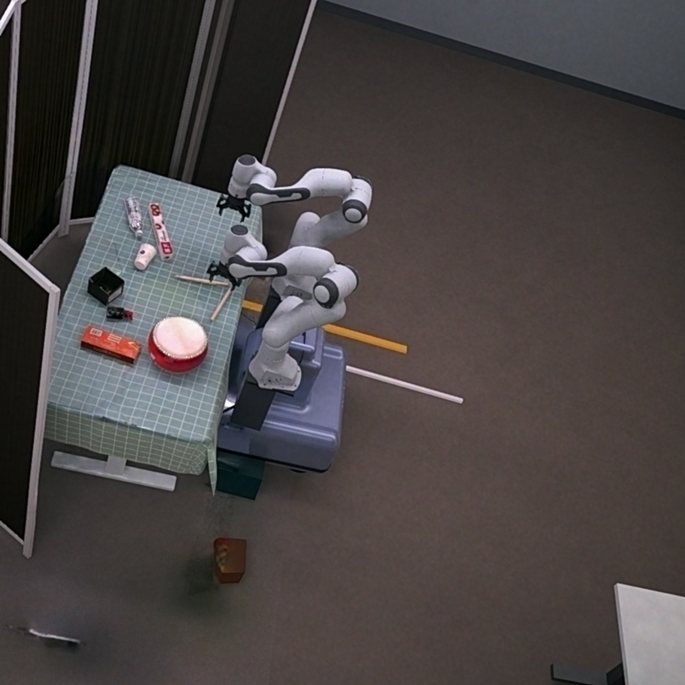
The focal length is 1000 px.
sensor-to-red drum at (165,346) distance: 4.02 m
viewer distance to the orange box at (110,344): 4.06 m
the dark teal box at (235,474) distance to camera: 4.60 m
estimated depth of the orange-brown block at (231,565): 4.39 m
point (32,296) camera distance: 3.02 m
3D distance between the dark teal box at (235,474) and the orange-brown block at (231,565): 0.43 m
